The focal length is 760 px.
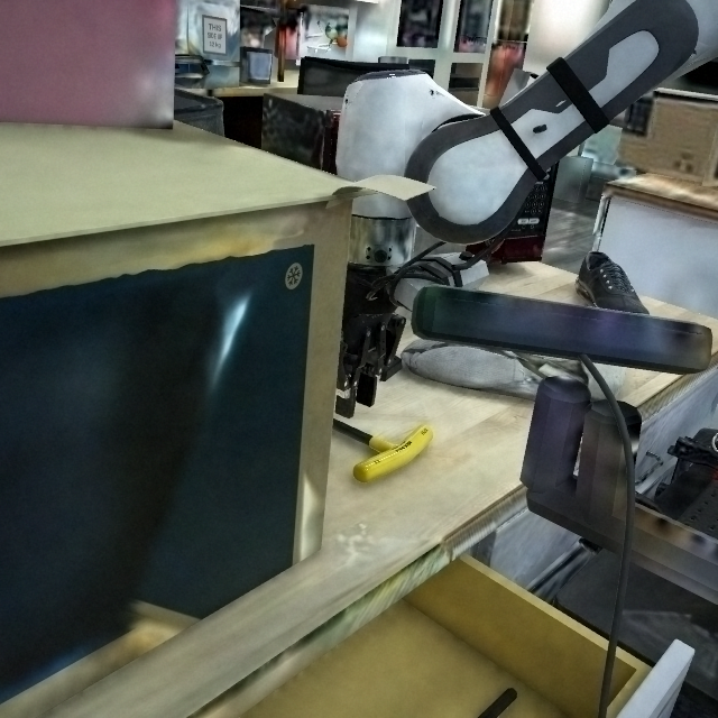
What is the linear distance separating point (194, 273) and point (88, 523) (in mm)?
171

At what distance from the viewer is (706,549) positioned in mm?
400

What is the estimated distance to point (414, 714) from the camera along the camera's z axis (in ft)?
2.405

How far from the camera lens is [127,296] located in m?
0.446

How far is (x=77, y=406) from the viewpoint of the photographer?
1.462ft

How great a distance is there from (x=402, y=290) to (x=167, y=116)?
256 millimetres

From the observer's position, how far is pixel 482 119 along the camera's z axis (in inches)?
23.92

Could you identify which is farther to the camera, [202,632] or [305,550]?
[305,550]

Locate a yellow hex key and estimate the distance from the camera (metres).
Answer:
(365, 470), 0.778 metres

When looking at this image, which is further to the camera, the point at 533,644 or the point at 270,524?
the point at 533,644

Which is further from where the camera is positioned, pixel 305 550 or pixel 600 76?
pixel 305 550

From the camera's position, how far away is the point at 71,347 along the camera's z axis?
0.430m

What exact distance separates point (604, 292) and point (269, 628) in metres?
0.938

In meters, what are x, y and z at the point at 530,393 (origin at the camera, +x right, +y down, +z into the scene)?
(0.225, 0.045, 1.001)

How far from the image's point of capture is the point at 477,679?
2.559ft

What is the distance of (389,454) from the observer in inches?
31.71

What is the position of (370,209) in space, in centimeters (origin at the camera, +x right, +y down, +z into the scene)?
(1.1, -14.1, 71.8)

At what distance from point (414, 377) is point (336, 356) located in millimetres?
435
